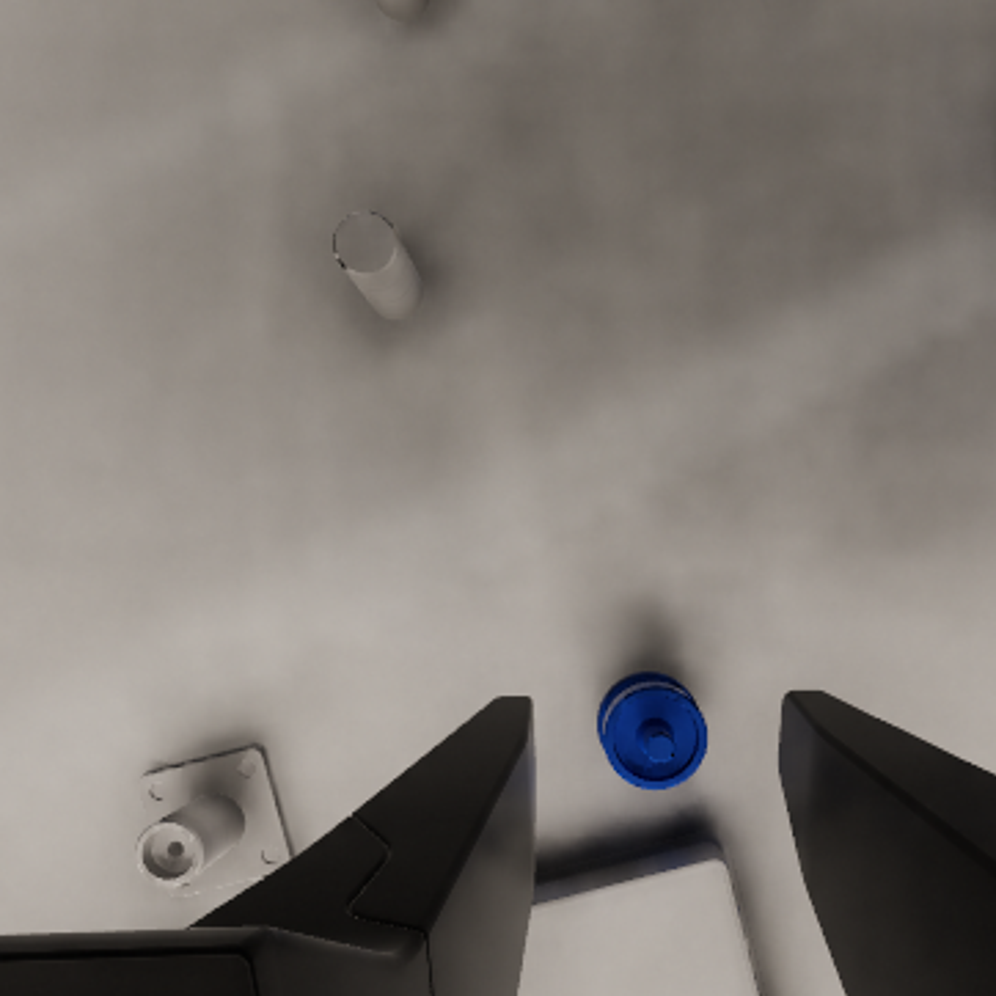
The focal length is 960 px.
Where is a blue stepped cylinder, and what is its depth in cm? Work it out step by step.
Location: (636, 741)
Edge pixels: (605, 753), (698, 707)
Size in the image = √((698 - 605)² + (753 - 707)²) = 104 px
True size ≈ 1.3 cm
Depth = focal length × true size / size in the image = 960 × 1.3 / 104 = 12.0 cm
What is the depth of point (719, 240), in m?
0.132
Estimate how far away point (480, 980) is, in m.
0.073
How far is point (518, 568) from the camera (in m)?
0.133
